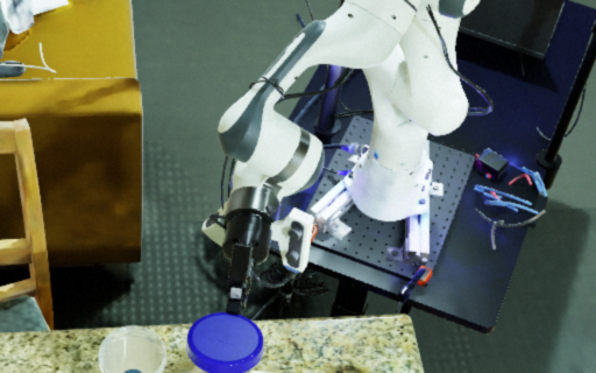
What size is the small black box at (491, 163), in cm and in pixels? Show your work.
Actual size ~ 6.6 cm
Edge pixels: (479, 156), (503, 171)
Size in pixels = sqrt((503 - 479)**2 + (171 - 156)**2) = 28 px
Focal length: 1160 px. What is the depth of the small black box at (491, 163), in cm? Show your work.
Distance from the camera = focal length * actual size / size in pixels = 1160 * 6.6 / 28 = 273.4 cm
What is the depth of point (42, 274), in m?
2.450
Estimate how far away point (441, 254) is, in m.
2.492
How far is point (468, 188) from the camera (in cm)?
263.1
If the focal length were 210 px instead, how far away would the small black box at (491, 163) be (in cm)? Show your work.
Distance from the camera = focal length * actual size / size in pixels = 210 * 6.6 / 28 = 49.5 cm
